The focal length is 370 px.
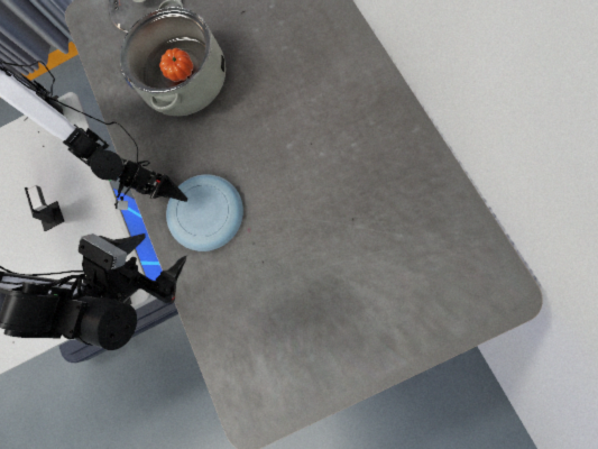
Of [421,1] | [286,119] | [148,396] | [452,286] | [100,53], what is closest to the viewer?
[421,1]

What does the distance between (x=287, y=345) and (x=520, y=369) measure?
0.81 meters

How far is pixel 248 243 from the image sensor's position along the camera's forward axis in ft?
3.00

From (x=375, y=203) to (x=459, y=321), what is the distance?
1.044 feet

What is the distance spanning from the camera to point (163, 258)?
3.051 ft

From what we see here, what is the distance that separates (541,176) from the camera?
66.3 cm

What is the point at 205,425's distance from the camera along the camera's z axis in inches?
61.07

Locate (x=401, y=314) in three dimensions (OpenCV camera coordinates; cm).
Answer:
(22.7, 20.2, 84.5)

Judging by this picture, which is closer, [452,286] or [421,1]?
[421,1]

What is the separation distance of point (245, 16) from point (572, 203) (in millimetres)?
920

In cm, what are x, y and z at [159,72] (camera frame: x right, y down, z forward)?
(-37.8, -41.2, 98.7)

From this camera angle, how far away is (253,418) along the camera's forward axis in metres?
0.83

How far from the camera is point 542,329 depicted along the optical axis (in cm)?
93.1

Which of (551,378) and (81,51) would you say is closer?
(551,378)

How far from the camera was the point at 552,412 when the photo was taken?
112.2 cm

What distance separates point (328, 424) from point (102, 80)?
148.0 cm

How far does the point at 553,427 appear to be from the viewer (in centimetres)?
116.8

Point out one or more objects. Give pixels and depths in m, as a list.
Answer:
- orange pumpkin [177, 65]: 0.925 m
- steamer [172, 94]: 0.885 m
- blue plate [205, 209]: 0.903 m
